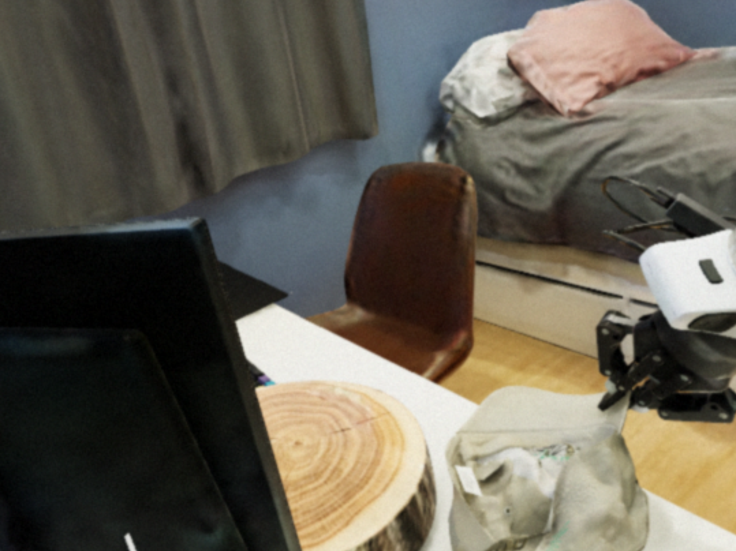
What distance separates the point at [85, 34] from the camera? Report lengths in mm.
1409
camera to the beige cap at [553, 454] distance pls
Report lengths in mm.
611
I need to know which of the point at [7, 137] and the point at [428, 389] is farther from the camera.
point at [7, 137]
